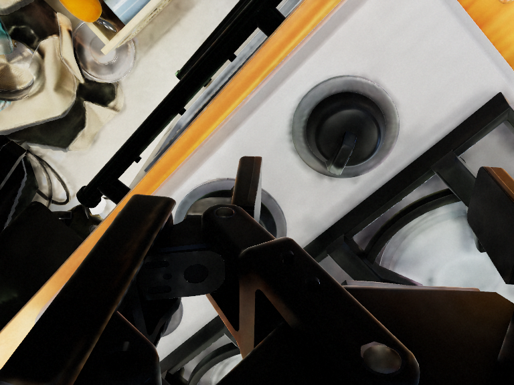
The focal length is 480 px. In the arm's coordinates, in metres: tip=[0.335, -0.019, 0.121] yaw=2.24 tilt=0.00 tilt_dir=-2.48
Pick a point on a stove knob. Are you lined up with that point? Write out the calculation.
Stove knob: at (330, 128)
Where the gripper would land: (350, 135)
Gap right in the image ~ -0.009 m
Gap up in the image ~ 0.002 m
Image right, in the arm's axes = (cos(yaw), sin(yaw)) = (cos(2.24), sin(2.24)) = (-0.620, 0.784)
Image up, in the arm's axes = (-sin(yaw), cos(yaw)) = (-0.784, -0.620)
Move = gap right * image right + gap up * image up = -0.009 * (-0.620, 0.784) + 0.002 * (-0.784, -0.620) = (0.004, -0.008) m
Goal = tip + move = (0.335, -0.019) + (0.004, -0.008) = (0.339, -0.027) m
Distance to move = sqrt(0.004**2 + (-0.008)**2) = 0.009 m
Lined up (within 0.02 m)? 0.009 < 0.02, so yes
